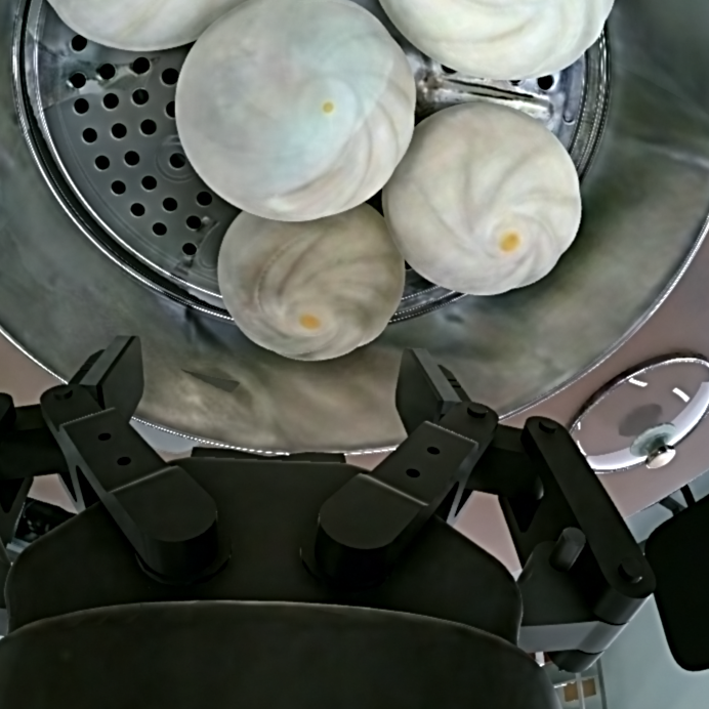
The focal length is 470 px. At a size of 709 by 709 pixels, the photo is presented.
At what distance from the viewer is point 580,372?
154 mm

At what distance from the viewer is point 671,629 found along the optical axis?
1152 millimetres

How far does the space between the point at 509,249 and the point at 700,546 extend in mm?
1654

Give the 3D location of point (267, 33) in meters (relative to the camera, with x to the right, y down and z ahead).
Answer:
(-0.020, -0.088, 0.105)

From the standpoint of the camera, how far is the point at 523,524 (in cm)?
10.5

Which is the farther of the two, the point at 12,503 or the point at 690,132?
the point at 690,132

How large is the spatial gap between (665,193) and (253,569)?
0.532ft

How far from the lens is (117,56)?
137 mm

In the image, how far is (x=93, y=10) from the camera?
0.095 metres

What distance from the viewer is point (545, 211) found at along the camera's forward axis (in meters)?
0.151

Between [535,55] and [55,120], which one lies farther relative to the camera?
[55,120]

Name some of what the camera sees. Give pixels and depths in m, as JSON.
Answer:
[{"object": "grey pot", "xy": [38, 136], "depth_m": 0.149}, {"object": "clear glass lid", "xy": [642, 426], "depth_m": 0.497}]

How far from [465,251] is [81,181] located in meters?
0.165

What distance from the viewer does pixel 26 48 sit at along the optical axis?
0.121 meters

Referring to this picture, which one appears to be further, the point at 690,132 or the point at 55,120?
the point at 55,120

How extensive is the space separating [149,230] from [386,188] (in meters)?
0.109

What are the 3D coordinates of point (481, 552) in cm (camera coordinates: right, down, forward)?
(2.2, 3.2, 7.1)

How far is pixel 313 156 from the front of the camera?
0.409 ft
